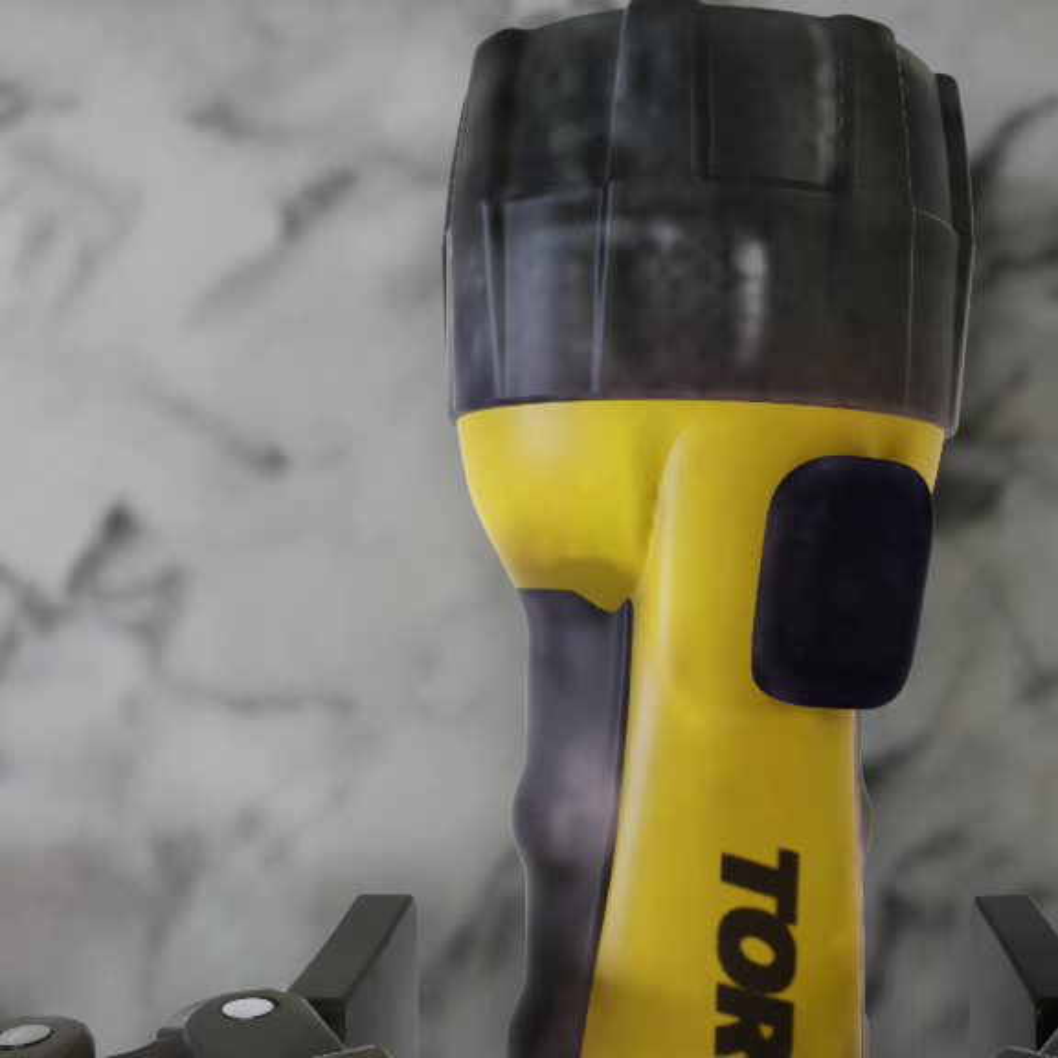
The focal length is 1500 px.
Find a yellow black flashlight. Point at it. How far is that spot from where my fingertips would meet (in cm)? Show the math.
Where the fingertips would meet: pixel (696, 954), depth ≈ 19.3 cm
Yellow black flashlight: pixel (656, 219), depth ≈ 15.9 cm
Ahead = object depth − fingertip depth = 15.9 − 19.3 = -3.4 cm
Right of the fingertips ≈ -0.4 cm
Down from the fingertips ≈ -8.7 cm
Straight-line distance = √(ahead² + right² + down²) = √((-3.4)² + (-0.4)² + (-8.7)²) = 9.3 cm
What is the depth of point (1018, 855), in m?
0.215
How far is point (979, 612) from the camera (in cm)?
21.8
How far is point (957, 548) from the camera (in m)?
0.219
